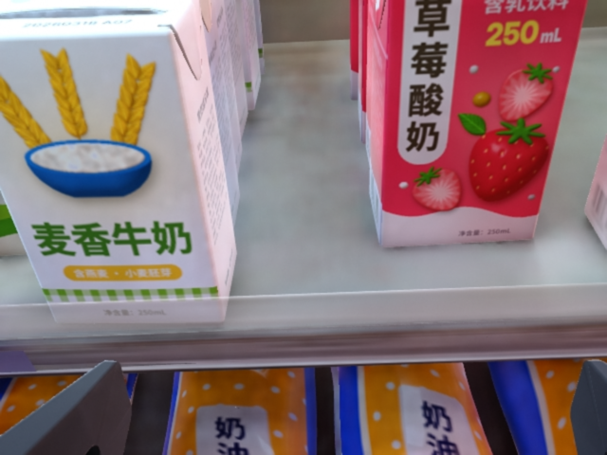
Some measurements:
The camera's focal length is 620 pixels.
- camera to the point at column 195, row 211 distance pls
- 19.5 centimeters.
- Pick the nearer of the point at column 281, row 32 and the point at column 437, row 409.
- The point at column 437, row 409.
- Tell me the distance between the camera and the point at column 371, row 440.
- 30.9 centimeters.
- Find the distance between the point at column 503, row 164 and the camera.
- 23.1 centimeters.
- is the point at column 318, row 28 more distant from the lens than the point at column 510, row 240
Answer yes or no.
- Yes.
